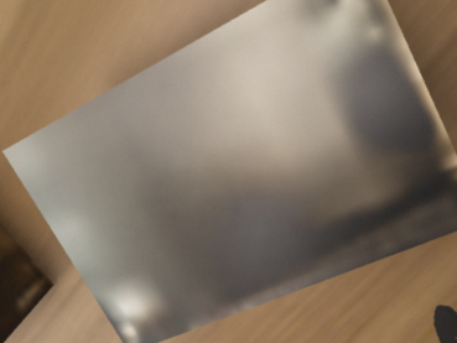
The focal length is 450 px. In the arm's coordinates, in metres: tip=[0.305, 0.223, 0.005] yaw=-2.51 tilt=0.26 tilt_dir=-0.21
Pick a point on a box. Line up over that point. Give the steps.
Box: pixel (258, 183)
Going straight down, the gripper lands at: (239, 204)
Gap right in the image ≈ 0.006 m
Gap up in the image ≈ 0.008 m
Image right, in the arm's axes = (cos(yaw), sin(yaw)) = (cos(-2.51), sin(-2.51)) = (-0.807, -0.590)
Image up, in the arm's axes = (-sin(yaw), cos(yaw)) = (0.590, -0.807)
Move = gap right × image right + gap up × image up = 0.006 × (-0.807, -0.590) + 0.008 × (0.590, -0.807) = (0.000, -0.010) m
New position = tip + move = (0.305, 0.223) + (0.000, -0.010) = (0.305, 0.213) m
Distance to move = √(0.000² + (-0.010)²) = 0.010 m
Lined up already (within 0.02 m)? 0.010 < 0.02, so yes
